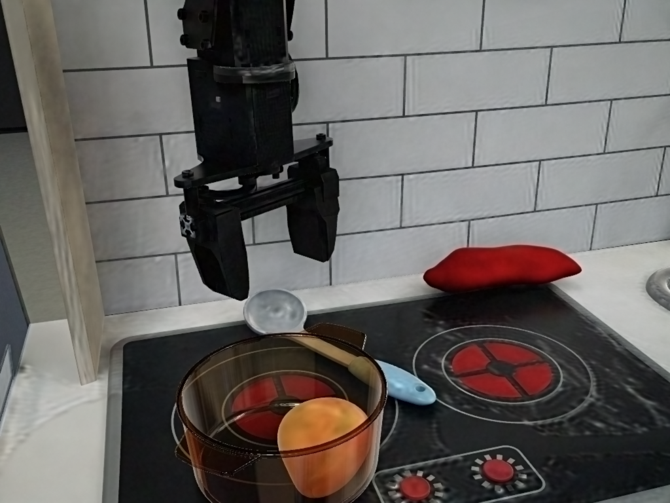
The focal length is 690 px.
Report the depth value at the red chili at (489, 265). Answer: 424 mm
Which has the larger depth value, point (257, 39) or point (363, 49)? Answer: Point (363, 49)
Tell me which of point (14, 440) and point (598, 188) is more distant from the lens. Answer: Point (598, 188)
For this image, determine the depth of point (282, 160). Answer: 341 mm
